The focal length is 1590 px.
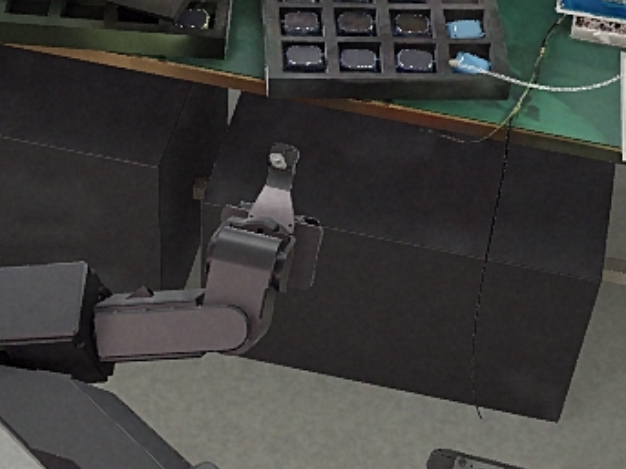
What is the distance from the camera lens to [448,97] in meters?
2.067

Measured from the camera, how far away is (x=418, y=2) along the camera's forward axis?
2.162m

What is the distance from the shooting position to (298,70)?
206.1cm

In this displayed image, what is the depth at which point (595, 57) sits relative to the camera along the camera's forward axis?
214.4 centimetres

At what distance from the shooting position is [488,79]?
2048 millimetres

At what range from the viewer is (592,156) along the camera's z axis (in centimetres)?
204.8

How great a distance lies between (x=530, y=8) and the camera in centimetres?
220.4

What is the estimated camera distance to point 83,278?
58.79 inches

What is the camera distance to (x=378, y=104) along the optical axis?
2.063 m
